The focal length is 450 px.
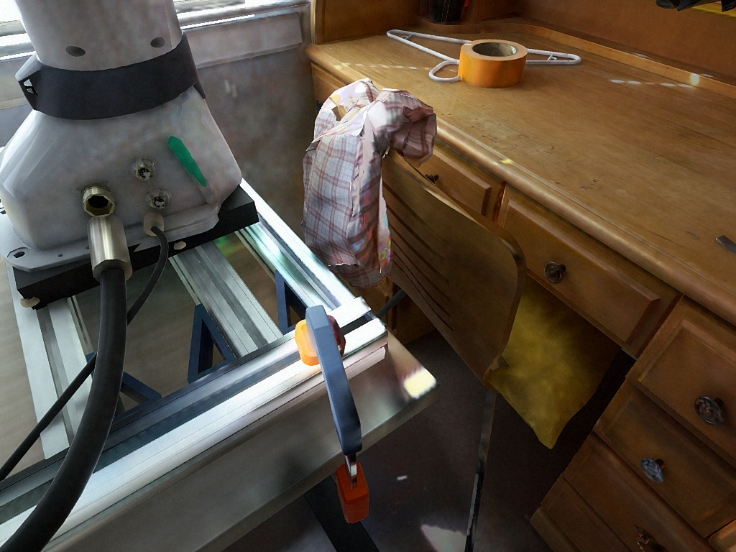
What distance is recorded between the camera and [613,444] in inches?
25.34

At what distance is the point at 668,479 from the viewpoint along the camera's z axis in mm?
574

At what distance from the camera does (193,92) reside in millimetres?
390

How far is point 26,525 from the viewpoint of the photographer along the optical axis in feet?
0.767

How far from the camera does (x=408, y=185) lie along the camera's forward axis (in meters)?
0.497

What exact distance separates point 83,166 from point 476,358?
530 millimetres

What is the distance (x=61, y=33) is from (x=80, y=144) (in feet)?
0.253

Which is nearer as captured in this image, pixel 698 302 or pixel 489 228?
pixel 489 228

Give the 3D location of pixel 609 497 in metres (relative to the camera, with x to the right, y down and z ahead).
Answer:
(0.371, 0.340, 0.684)

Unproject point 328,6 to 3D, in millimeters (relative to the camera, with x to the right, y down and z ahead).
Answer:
(-83, -571, 945)

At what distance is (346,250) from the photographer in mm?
594

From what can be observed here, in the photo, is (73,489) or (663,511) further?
(663,511)

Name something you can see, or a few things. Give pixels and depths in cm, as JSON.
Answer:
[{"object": "plaid cloth", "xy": [353, 249], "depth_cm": 58.3}, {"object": "wooden chair", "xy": [477, 314], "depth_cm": 54.2}, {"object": "orange tape roll", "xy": [507, 62], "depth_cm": 75.5}, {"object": "white hanger", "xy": [452, 62], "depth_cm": 87.0}]

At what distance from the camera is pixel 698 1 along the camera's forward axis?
352 millimetres

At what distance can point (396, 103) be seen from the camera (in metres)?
0.512

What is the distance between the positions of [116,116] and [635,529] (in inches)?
32.93

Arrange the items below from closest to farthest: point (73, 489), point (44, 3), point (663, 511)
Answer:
1. point (73, 489)
2. point (44, 3)
3. point (663, 511)

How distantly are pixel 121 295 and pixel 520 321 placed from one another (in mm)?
596
